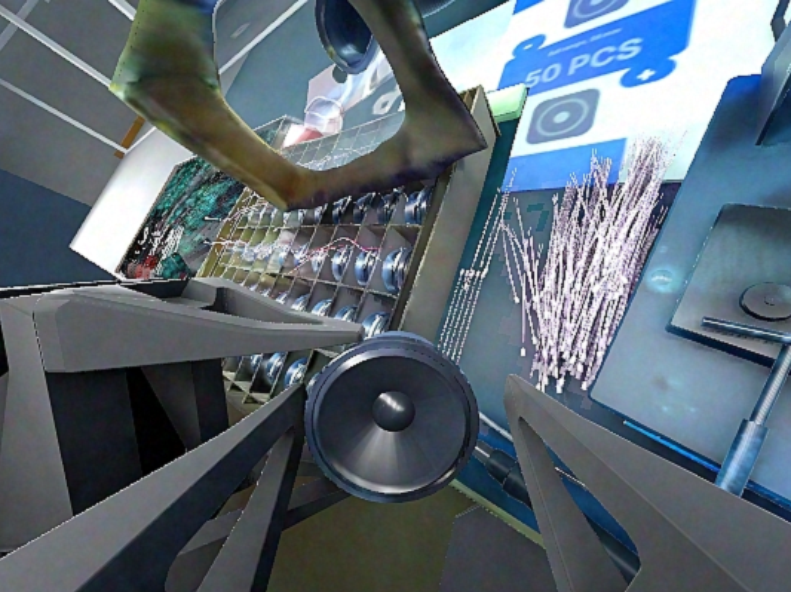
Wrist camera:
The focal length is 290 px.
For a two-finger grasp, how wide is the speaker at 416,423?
about 5.9 cm

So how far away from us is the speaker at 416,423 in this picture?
about 10.5 cm

